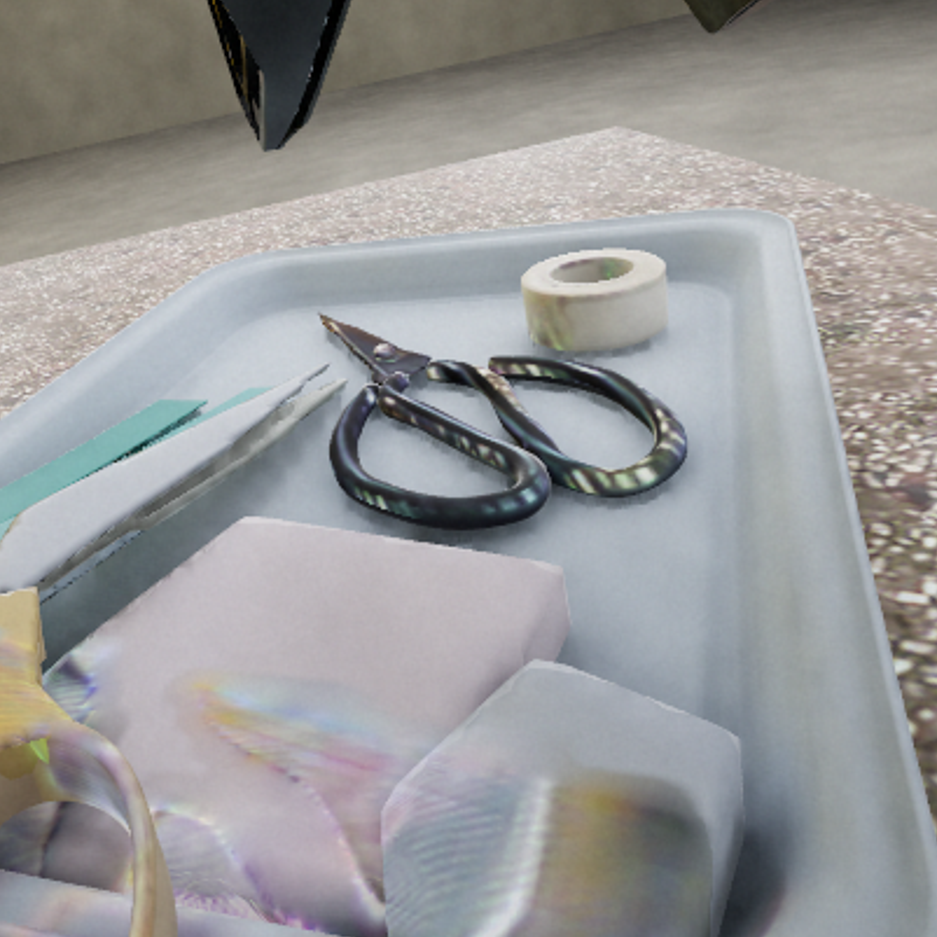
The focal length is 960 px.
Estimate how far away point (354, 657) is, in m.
0.154
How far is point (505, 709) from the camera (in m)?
0.134
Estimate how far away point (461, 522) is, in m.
0.201
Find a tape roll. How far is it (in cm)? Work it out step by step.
Location: (636, 302)
Edges: (523, 300), (667, 300)
Size in pixels = 667 - 523 = 144 px
True size: about 4.1 cm
Distance = focal length * true size / size in pixels = 960 * 4.1 / 144 = 27.3 cm
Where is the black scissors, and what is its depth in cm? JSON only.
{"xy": [365, 489], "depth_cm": 21.6}
